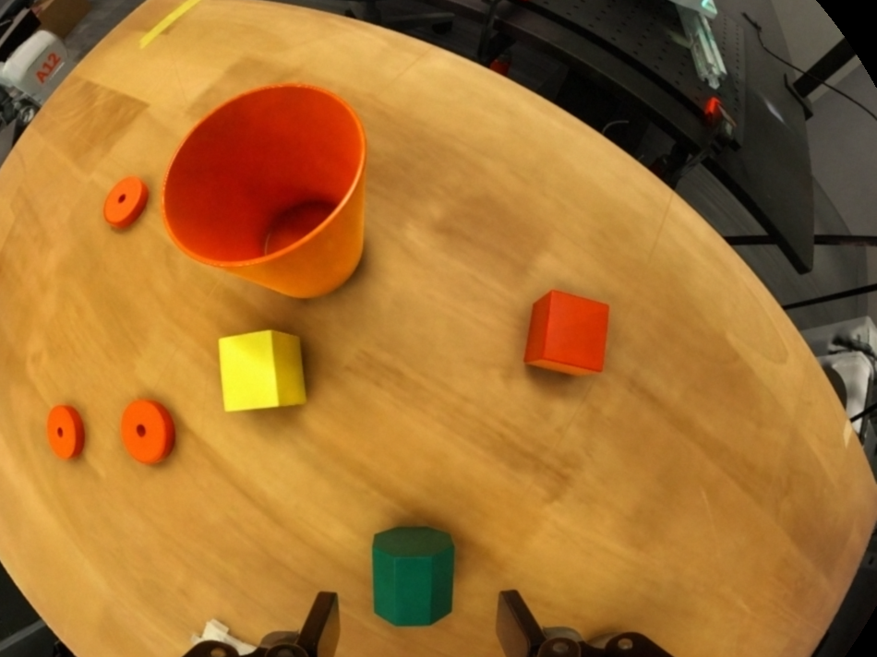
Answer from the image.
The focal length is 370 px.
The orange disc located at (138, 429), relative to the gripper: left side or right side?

Left.

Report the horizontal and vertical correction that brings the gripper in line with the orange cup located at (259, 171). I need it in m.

Left 0.074 m; up 0.187 m.

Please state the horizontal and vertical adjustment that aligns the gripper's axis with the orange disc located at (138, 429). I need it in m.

Left 0.157 m; up 0.060 m.

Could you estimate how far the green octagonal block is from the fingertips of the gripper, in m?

Approximately 0.017 m.

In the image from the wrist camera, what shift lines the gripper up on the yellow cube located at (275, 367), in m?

Left 0.062 m; up 0.096 m.

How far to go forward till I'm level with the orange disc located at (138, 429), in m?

Approximately 0.043 m.

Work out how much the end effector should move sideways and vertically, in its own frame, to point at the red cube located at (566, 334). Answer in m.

Right 0.068 m; up 0.111 m.

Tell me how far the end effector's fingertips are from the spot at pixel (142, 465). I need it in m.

Approximately 0.174 m.

